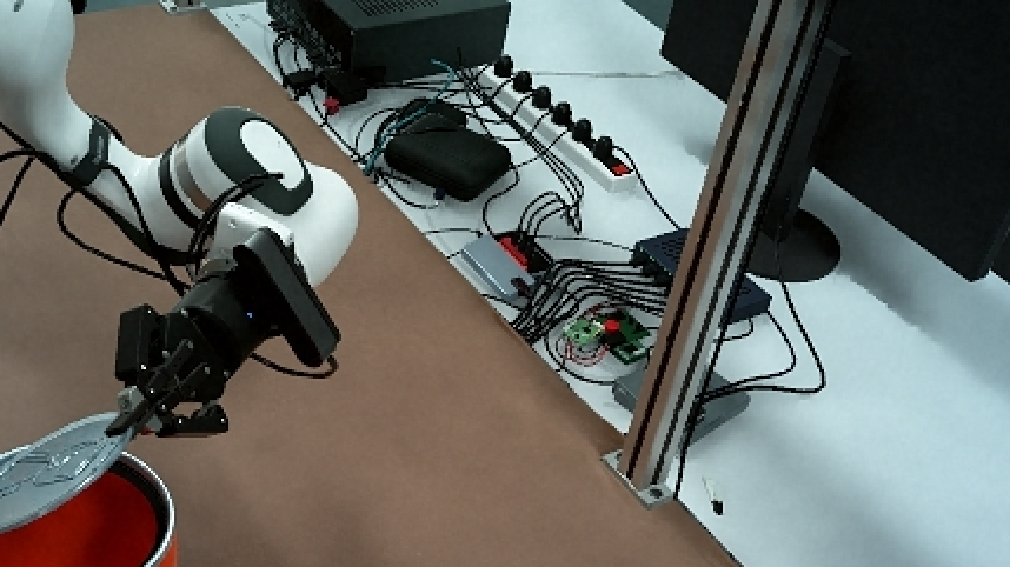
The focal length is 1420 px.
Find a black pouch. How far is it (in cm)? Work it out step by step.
Position in the image: (469, 172)
Endpoints: (400, 134), (498, 180)
Size in pixels = √((498 − 400)² + (180 − 134)²) = 108 px
Actual size ≈ 14.9 cm
Distance from the camera = focal length × actual size / size in pixels = 1420 × 14.9 / 108 = 195.9 cm
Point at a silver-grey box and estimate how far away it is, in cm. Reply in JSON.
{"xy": [495, 255], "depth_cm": 181.7}
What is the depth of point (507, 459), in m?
1.544
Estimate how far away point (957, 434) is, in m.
1.703
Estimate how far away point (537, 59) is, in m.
2.300
